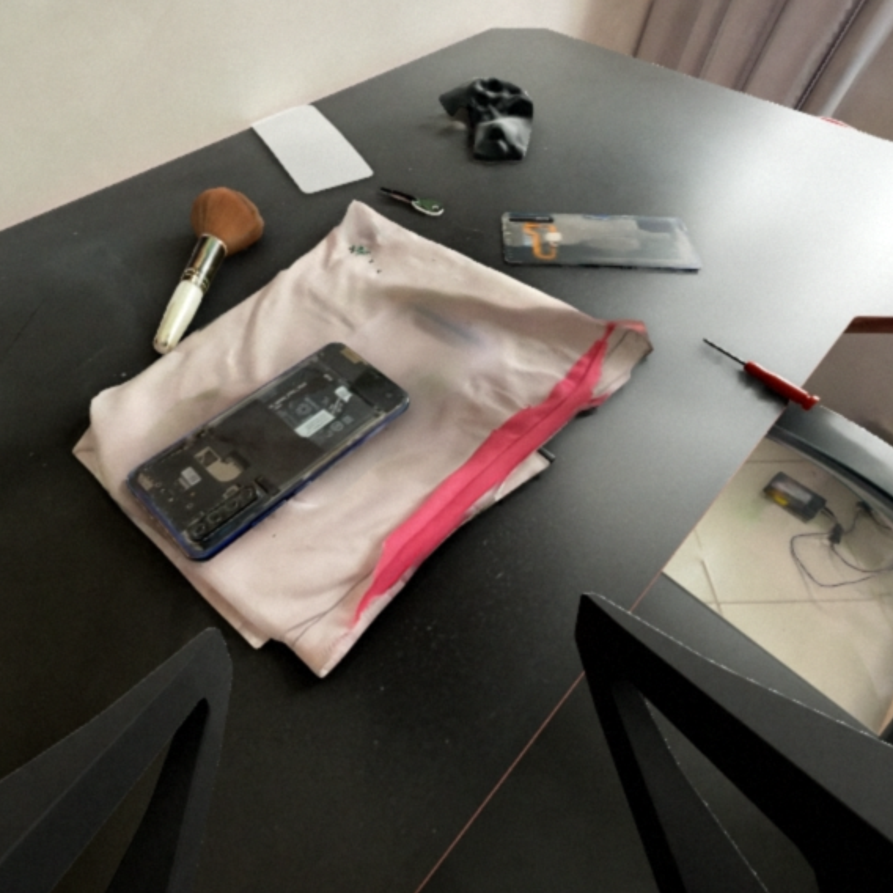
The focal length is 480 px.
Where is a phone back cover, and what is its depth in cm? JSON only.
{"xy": [610, 242], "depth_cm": 39.5}
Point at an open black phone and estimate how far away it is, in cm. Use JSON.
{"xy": [327, 398], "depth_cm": 29.5}
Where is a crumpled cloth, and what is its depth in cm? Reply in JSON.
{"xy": [496, 132], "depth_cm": 45.4}
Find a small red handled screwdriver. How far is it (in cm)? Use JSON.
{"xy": [760, 371], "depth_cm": 31.7}
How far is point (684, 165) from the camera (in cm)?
46.0
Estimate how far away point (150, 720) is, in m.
0.079
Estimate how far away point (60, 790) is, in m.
0.060
